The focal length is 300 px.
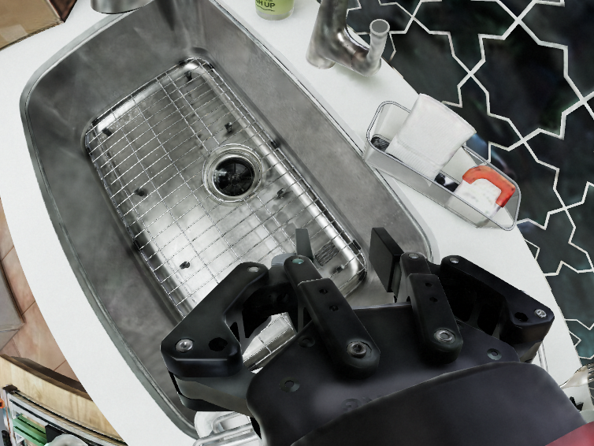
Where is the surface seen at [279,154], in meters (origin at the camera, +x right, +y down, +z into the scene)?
(-0.037, -0.144, 0.618)

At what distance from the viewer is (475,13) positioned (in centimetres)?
23.6

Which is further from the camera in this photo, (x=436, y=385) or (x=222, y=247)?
(x=222, y=247)

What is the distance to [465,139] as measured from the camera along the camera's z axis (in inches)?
11.52

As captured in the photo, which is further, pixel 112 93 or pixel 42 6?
pixel 112 93

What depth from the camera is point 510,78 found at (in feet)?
0.84

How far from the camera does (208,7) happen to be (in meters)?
0.47

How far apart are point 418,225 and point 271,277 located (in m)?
0.32

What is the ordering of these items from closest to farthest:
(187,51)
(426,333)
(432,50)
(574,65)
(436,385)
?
(436,385), (426,333), (574,65), (432,50), (187,51)

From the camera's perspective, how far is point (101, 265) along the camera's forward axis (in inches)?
15.48

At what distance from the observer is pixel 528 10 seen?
181 mm

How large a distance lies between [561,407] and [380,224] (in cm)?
45.2

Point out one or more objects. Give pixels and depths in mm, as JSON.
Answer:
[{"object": "taller green soap bottle", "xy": [279, 1], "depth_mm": 374}, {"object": "white sponge", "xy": [435, 131], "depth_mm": 306}, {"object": "wire grid", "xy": [137, 244], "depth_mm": 546}, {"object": "steel fork", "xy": [580, 373], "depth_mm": 191}, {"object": "clear sponge holder", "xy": [380, 140], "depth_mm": 384}, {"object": "faucet", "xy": [332, 39], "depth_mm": 335}]

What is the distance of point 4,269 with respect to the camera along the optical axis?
1103mm

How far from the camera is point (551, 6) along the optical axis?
15.6 cm

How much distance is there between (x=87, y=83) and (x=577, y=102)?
822mm

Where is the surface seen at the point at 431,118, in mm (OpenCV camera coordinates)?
(149, -116, 298)

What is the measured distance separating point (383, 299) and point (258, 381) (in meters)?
0.41
